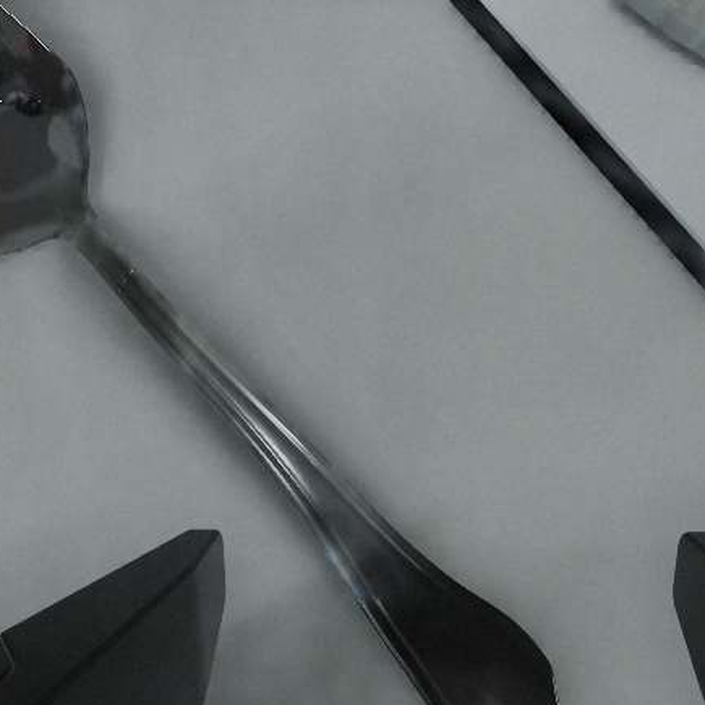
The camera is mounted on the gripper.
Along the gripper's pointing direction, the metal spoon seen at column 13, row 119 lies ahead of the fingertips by 4.0in.
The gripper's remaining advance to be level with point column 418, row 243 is 3.3in.
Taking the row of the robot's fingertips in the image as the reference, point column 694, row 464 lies above it.
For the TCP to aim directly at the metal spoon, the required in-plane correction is 3.6in to the left and 2.2in up.
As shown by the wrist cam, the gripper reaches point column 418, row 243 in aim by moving up.
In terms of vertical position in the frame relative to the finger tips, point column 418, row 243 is further up.
